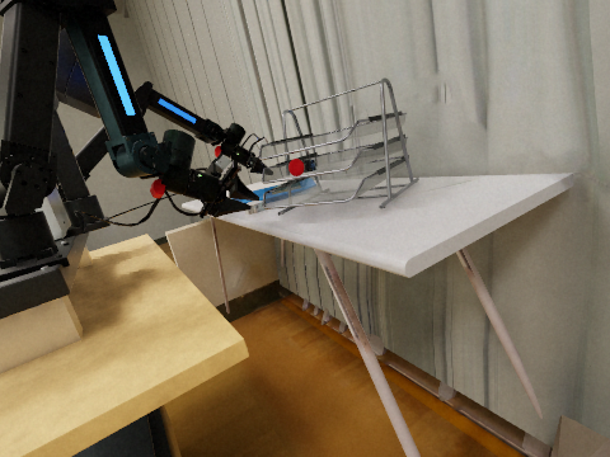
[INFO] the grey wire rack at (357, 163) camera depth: 24.7 in
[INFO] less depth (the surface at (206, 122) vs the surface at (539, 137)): The surface at (539, 137)
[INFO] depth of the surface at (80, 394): 12.7 in
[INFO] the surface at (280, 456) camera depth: 38.0 in
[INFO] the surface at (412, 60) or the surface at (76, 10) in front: The surface at (76, 10)
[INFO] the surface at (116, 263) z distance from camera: 32.3 in
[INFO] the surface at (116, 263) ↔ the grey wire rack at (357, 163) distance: 26.1 in
